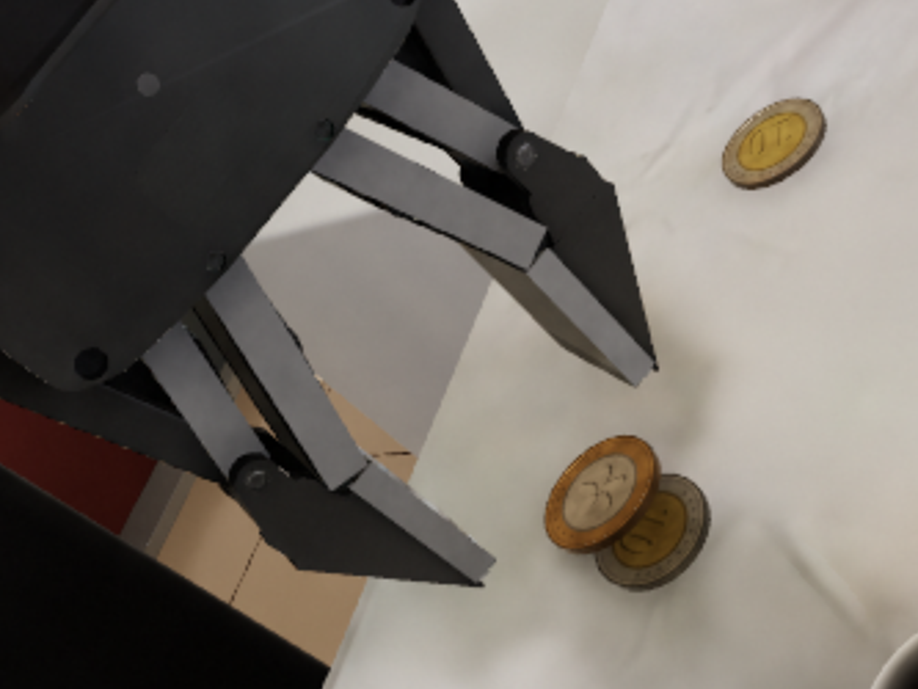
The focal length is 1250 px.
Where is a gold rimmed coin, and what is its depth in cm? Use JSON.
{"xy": [613, 502], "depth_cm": 26.4}
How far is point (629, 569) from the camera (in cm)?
25.4
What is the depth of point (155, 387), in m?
0.203
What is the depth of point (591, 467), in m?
0.277
